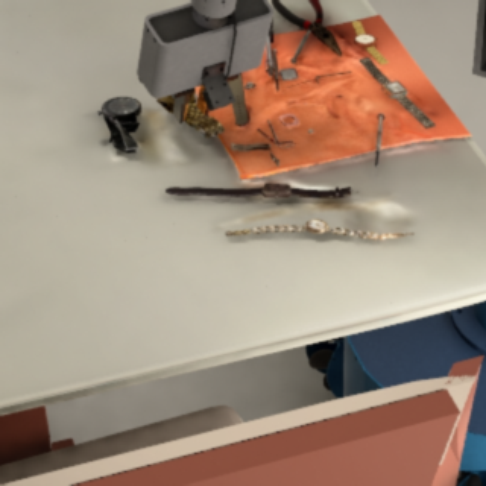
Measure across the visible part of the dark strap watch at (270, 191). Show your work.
Actual size ≈ 19.9 cm
Opposite edges: (165, 191), (350, 191)
Apparent size = 350 - 165 = 185 px
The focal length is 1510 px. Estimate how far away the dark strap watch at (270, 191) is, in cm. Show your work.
Distance = focal length × actual size / apparent size = 1510 × 19.9 / 185 = 162.4 cm
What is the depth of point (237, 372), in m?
2.54
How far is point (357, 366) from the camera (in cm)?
217.4
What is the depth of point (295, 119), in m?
1.74
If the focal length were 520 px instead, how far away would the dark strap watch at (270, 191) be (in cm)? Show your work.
Distance = focal length × actual size / apparent size = 520 × 19.9 / 185 = 55.9 cm
